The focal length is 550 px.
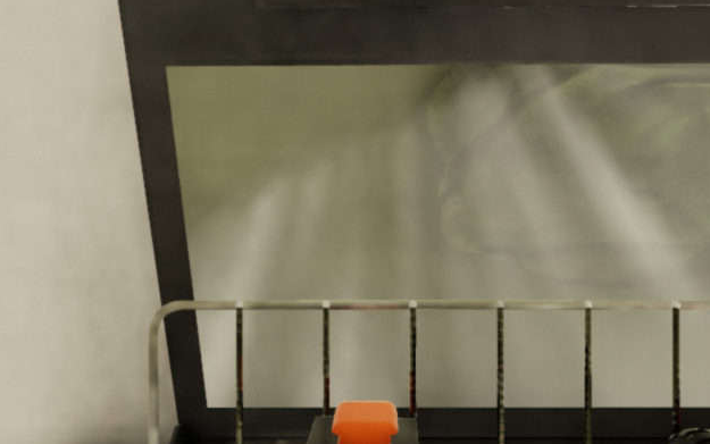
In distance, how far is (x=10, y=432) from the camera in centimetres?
24.7

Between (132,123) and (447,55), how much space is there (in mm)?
143

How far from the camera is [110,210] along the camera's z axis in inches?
9.42

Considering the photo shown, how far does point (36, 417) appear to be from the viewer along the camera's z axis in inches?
9.68

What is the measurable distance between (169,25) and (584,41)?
0.120 meters

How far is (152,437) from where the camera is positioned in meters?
0.157

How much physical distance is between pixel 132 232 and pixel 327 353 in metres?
0.127

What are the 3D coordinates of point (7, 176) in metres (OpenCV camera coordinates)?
(-0.147, -0.019, 0.241)

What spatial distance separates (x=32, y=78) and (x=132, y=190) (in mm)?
62

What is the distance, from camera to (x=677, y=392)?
5.78 inches

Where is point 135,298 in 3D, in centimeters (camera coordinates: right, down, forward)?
(-9.3, 3.2, 24.1)

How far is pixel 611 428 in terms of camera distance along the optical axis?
0.200 meters

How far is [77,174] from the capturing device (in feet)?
0.785

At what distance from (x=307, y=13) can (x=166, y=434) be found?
7.31 inches

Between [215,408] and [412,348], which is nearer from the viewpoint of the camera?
[412,348]

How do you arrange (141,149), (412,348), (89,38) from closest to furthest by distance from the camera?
(412,348) < (141,149) < (89,38)

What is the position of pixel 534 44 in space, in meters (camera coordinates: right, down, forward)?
(0.052, -0.052, 0.159)

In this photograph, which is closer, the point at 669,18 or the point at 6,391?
the point at 669,18

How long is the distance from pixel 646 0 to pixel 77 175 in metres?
0.222

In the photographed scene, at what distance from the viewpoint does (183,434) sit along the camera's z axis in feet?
0.684

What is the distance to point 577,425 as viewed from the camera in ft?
0.657

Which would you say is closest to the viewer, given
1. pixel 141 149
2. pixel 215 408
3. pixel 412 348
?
pixel 412 348

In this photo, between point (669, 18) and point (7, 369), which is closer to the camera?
point (669, 18)
